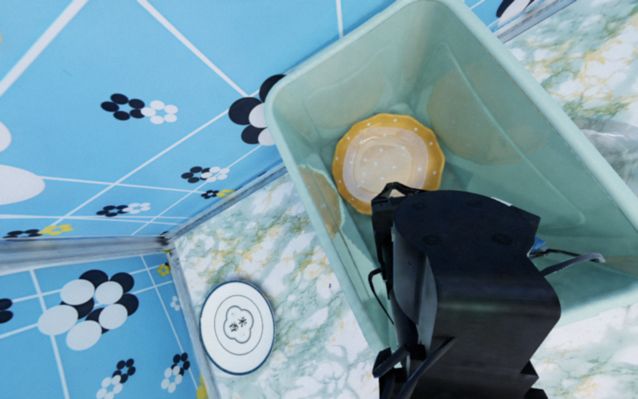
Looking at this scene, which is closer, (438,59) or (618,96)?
(438,59)

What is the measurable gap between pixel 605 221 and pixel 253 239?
1.624 feet

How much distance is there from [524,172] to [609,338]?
29.7cm

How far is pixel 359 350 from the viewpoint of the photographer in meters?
0.384

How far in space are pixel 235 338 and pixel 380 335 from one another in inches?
14.46

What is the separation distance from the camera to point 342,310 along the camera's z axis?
0.400 meters

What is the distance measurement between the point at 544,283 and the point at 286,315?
0.436m

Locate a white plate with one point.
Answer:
(225, 332)

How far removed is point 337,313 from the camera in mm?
402

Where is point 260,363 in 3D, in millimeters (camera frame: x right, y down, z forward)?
(-115, 319, 411)

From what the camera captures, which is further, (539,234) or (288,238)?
(288,238)

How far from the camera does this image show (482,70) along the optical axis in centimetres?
23.1

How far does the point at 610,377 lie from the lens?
11.62 inches

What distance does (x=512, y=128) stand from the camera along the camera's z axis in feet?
0.757

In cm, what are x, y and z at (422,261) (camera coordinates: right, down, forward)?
(4.6, 2.7, 9.3)

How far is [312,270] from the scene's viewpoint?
0.425 metres

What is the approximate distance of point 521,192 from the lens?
0.258 metres

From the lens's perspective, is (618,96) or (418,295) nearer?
(418,295)
